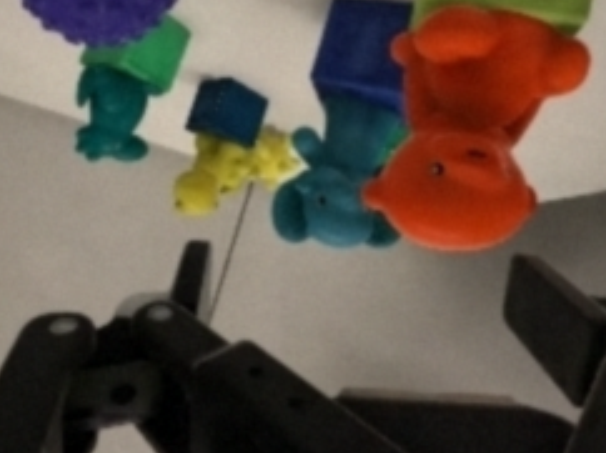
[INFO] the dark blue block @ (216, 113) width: 7.1 cm.
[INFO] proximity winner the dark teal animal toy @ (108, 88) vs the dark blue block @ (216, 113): The dark teal animal toy.
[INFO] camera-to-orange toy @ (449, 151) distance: 17.6 cm.
